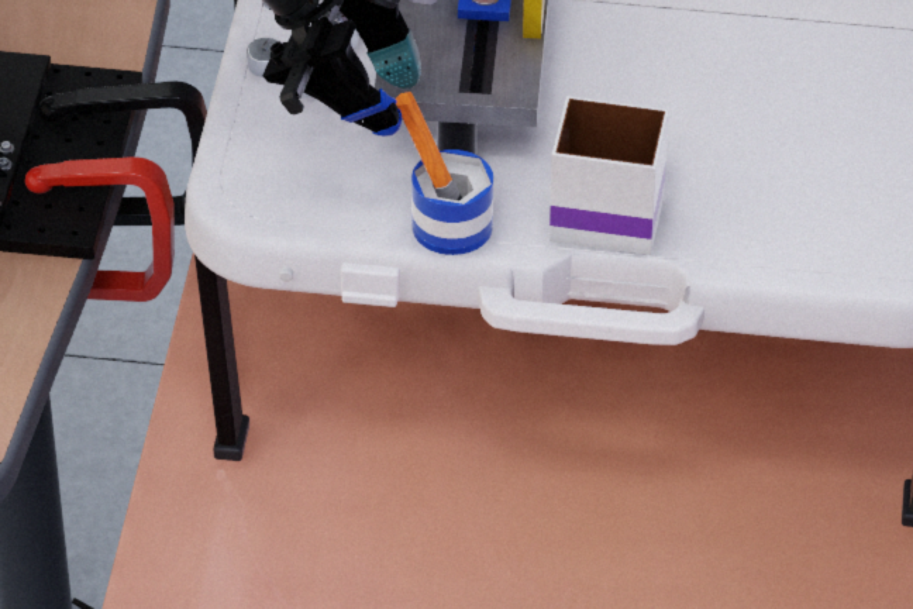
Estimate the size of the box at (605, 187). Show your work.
Real span ~ 9.3 cm
Edge pixels: (598, 248), (617, 103)
Span in pixels = sqrt((617 - 598)**2 + (248 - 103)**2) = 146 px
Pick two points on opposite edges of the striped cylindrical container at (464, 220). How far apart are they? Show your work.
Real span ~ 5.2 cm
Edge pixels: (411, 202), (492, 202)
Span in pixels = 492 - 411 = 81 px
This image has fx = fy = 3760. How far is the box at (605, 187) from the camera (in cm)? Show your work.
Distance from the camera = focal length * real span / span in pixels = 3760 * 9.3 / 146 = 239.5 cm
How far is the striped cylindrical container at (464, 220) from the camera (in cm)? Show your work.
Distance from the camera = focal length * real span / span in pixels = 3760 * 5.2 / 81 = 241.4 cm
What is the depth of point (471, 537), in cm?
252.3
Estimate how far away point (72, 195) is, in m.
2.699
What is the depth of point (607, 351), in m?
2.648
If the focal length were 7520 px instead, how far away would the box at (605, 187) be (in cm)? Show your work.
Distance from the camera = focal length * real span / span in pixels = 7520 * 9.3 / 146 = 479.0 cm
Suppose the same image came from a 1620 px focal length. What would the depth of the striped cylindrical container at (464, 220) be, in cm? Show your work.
Distance from the camera = focal length * real span / span in pixels = 1620 * 5.2 / 81 = 104.0 cm
